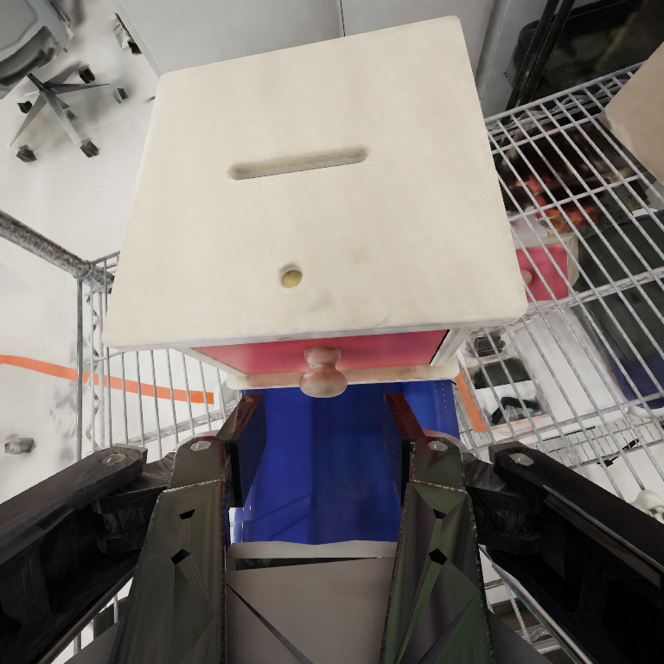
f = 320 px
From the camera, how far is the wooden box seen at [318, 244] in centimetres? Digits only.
11.7
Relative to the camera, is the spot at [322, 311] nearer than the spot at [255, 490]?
Yes.
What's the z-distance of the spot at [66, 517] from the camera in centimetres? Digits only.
6.3
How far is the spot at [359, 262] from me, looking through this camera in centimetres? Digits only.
11.2
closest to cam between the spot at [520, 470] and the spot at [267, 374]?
spot at [520, 470]
